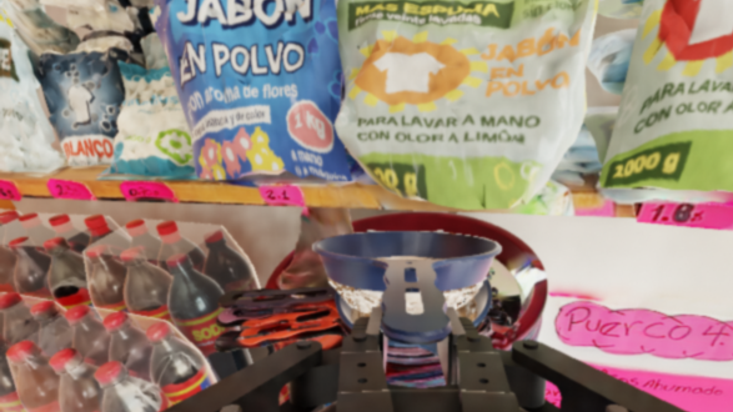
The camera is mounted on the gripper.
the detergent bag at [488, 71] L/R of the gripper: Right
forward gap from the gripper tips along the gripper's pointing direction to the detergent bag at [488, 71]: 10.6 centimeters
the detergent bag at [488, 71] vertical alignment error from the gripper axis, hand camera: 13.5 centimeters up
